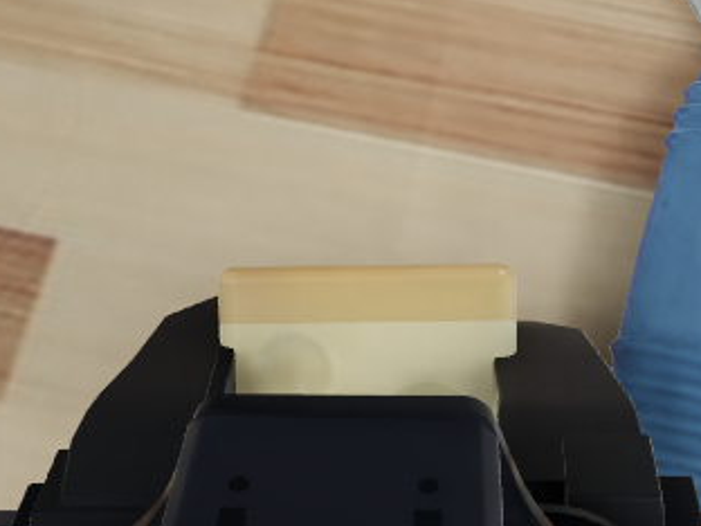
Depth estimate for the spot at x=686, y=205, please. about 24.2 centimetres
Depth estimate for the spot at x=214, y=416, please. about 14.0 centimetres
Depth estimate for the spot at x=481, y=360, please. about 19.4 centimetres
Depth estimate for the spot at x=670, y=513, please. about 17.0 centimetres
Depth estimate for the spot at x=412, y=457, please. about 13.4 centimetres
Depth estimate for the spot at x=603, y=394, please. about 18.2 centimetres
